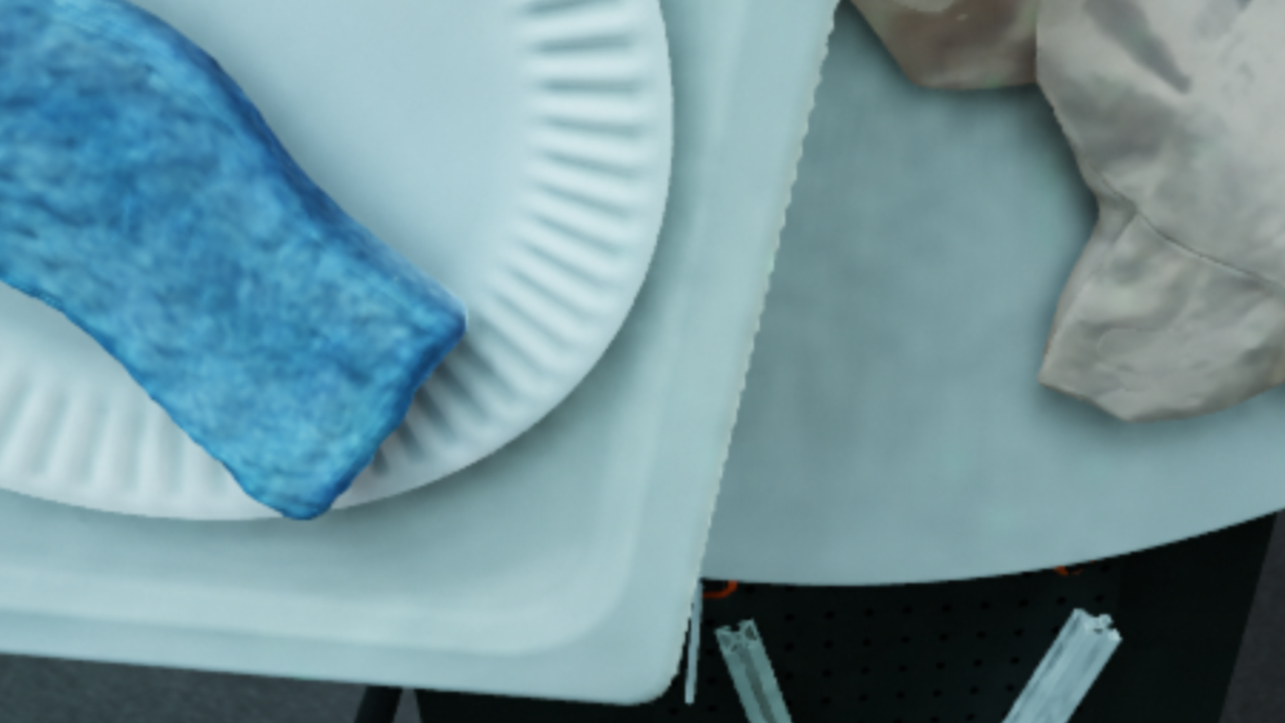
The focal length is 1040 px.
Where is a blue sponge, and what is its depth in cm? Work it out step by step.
Position in the image: (195, 267)
Endpoints: (86, 334), (257, 108)
Size in the image = sqrt((257 - 86)^2 + (334 - 108)^2) = 283 px
Actual size: about 6.3 cm
Distance = focal length * actual size / size in the image = 1040 * 6.3 / 283 = 23.2 cm
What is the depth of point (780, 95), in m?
0.227
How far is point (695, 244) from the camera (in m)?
0.242
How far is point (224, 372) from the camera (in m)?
0.229
